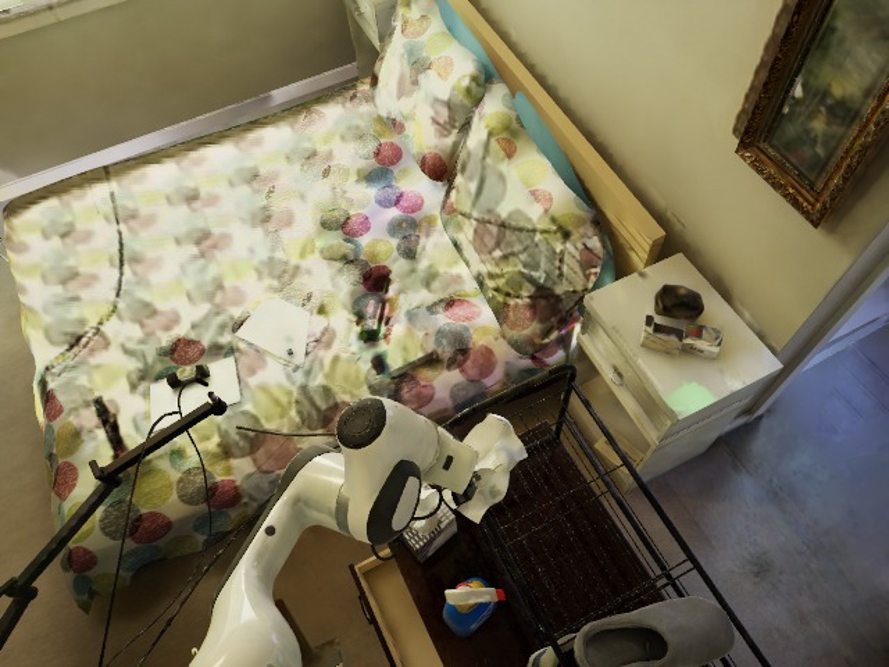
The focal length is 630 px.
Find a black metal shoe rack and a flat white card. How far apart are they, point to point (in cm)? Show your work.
Black metal shoe rack: at (673, 531), depth ~ 112.9 cm
Flat white card: at (275, 328), depth ~ 223.3 cm
Offset in the image plane ~ 107.2 cm
Depth offset = 223.3 - 112.9 = 110.4 cm
Straight-line distance = sqrt(offset in the image plane**2 + depth offset**2) = sqrt(107.2**2 + 110.4**2) = 153.9 cm
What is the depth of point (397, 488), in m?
0.772
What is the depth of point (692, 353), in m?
1.780
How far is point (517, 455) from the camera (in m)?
1.066
